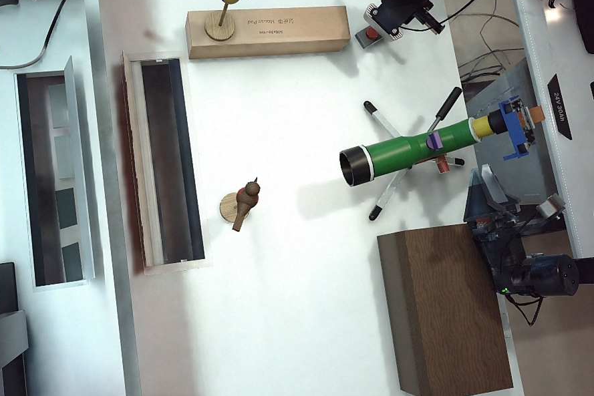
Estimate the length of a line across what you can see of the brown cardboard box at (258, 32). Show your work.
True span ~ 30.1 cm
Endpoints: (185, 35), (349, 29)
Apparent span = sqrt((349 - 185)**2 + (35 - 29)**2) = 164 px
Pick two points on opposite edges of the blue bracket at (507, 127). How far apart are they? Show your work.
True span ~ 4.1 cm
Endpoints: (494, 130), (521, 126)
Apparent span = sqrt((521 - 494)**2 + (130 - 126)**2) = 27 px
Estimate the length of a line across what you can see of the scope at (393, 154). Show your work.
True span ~ 21.7 cm
Endpoints: (341, 170), (474, 131)
Apparent span = sqrt((474 - 341)**2 + (170 - 131)**2) = 139 px
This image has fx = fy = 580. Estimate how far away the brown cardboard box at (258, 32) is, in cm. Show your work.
Distance = focal length * true span / apparent span = 580 * 30.1 / 164 = 106.5 cm
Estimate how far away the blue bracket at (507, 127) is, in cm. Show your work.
Distance = focal length * true span / apparent span = 580 * 4.1 / 27 = 88.1 cm
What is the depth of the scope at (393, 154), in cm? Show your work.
Distance = focal length * true span / apparent span = 580 * 21.7 / 139 = 90.5 cm
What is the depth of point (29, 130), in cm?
100.5
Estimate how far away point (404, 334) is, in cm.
101.0
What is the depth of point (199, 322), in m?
1.001
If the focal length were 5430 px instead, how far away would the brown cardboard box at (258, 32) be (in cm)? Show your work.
Distance = focal length * true span / apparent span = 5430 * 30.1 / 164 = 996.6 cm
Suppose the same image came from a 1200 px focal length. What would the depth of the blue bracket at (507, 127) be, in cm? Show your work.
Distance = focal length * true span / apparent span = 1200 * 4.1 / 27 = 182.2 cm
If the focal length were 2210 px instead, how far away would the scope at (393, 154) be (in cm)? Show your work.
Distance = focal length * true span / apparent span = 2210 * 21.7 / 139 = 345.0 cm
